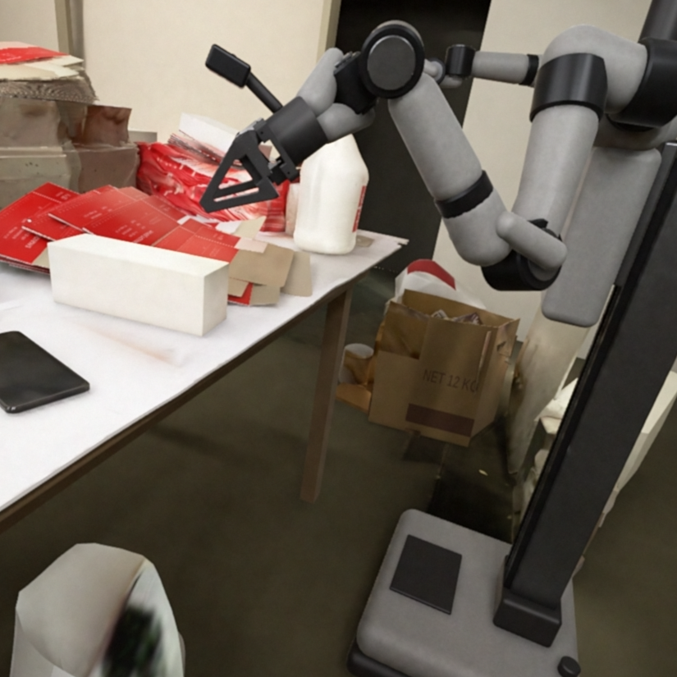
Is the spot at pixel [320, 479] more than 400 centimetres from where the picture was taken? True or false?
False.

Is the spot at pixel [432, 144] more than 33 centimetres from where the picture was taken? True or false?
True.

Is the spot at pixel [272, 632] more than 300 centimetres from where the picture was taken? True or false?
False.

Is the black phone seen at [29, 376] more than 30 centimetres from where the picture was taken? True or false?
True.

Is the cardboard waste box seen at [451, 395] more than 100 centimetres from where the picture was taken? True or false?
True.

